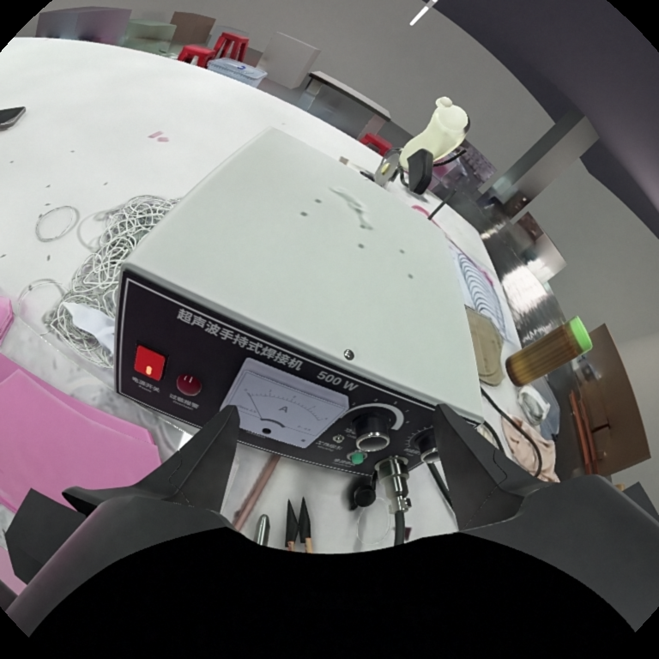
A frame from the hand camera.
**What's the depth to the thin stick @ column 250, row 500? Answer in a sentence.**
The thin stick @ column 250, row 500 lies at roughly 197 mm from the camera.

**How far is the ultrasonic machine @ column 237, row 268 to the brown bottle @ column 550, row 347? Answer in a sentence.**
As the crow flies, the ultrasonic machine @ column 237, row 268 to the brown bottle @ column 550, row 347 is 559 mm.

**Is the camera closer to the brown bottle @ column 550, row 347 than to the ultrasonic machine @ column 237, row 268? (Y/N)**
N.

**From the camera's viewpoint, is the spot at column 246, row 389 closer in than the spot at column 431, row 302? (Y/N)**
Y.

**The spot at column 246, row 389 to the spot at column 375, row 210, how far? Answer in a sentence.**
The distance separating the spot at column 246, row 389 and the spot at column 375, row 210 is roughly 217 mm.

